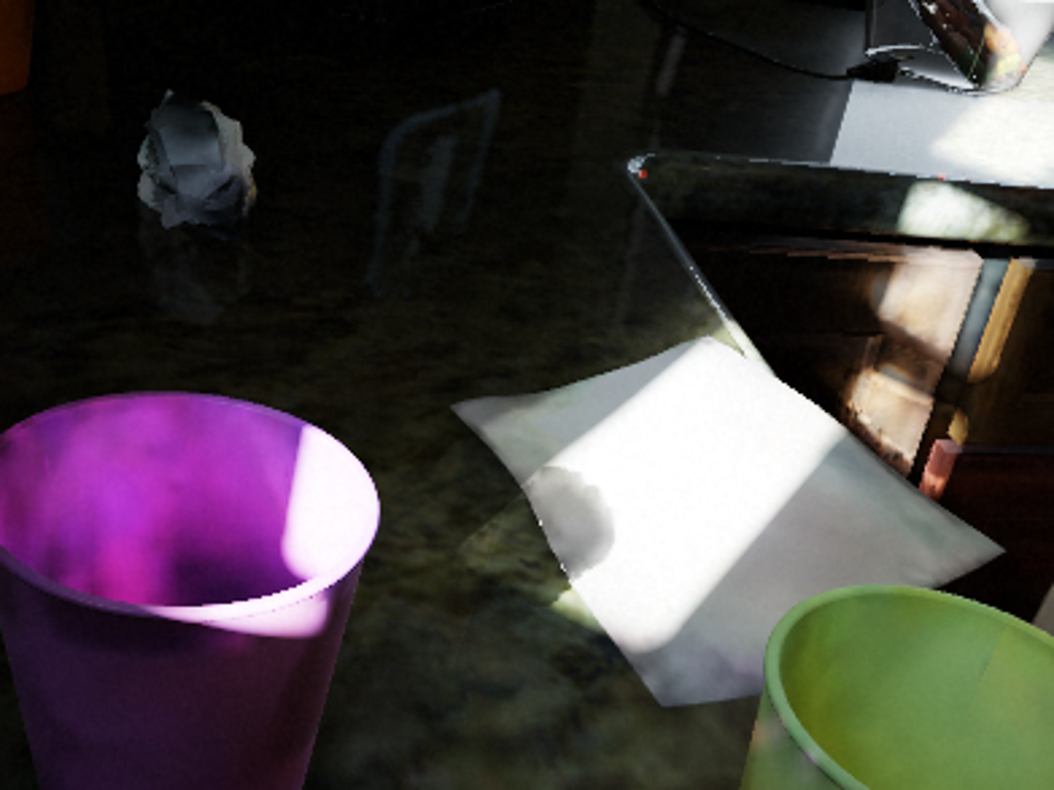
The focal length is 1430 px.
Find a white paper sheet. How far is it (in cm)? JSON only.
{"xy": [656, 448], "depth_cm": 52.1}
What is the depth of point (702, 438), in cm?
53.5
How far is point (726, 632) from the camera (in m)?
0.436
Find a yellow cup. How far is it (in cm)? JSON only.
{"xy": [923, 758], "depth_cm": 33.3}
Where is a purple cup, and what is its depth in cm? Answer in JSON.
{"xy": [176, 713], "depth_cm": 28.9}
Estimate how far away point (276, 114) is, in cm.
74.2
